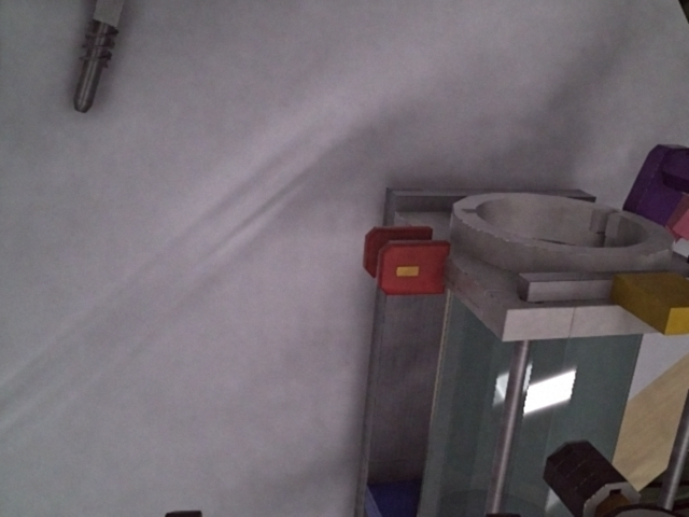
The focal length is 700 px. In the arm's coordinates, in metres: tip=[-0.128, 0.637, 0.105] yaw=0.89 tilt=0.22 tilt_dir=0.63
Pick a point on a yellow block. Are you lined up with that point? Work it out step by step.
Yellow block: at (669, 288)
Going straight down, the gripper lands at: (242, 261)
Offset right in the picture ≈ 0.127 m
Offset up in the picture ≈ 0.037 m (as if seen from straight overhead; perspective puts the point's pixel below the landing spot)
Picture right, in the arm's axes = (cos(yaw), sin(yaw)) = (cos(0.89), sin(0.89)) = (0.629, 0.777)
Picture up, in the arm's axes = (-sin(yaw), cos(yaw)) = (-0.777, 0.629)
Move = offset right · picture right + offset up · picture up = 0.127 · (0.629, 0.777) + 0.037 · (-0.777, 0.629) = (0.051, 0.122) m
Goal = tip + move = (-0.128, 0.637) + (0.051, 0.122) = (-0.077, 0.759) m
Length of the move = √(0.051² + 0.122²) = 0.132 m
Lined up (within 0.02 m)? 0.132 ≥ 0.02, so no
